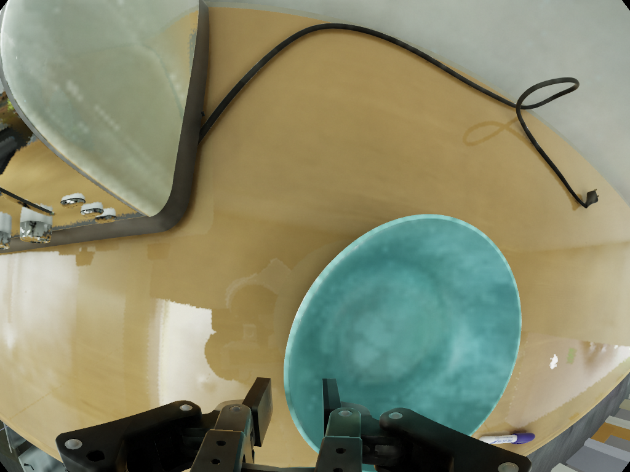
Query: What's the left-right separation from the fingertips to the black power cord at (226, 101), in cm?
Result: About 6.3 centimetres to the left, I think.
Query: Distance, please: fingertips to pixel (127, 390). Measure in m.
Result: Something like 0.153 metres.
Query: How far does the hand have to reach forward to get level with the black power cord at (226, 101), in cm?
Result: It's 3.5 centimetres.
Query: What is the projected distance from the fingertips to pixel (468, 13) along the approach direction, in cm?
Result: I'd say 2.0 centimetres.
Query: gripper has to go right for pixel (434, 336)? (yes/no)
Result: Yes
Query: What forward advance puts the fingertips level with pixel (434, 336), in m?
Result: Roughly 0.074 metres.
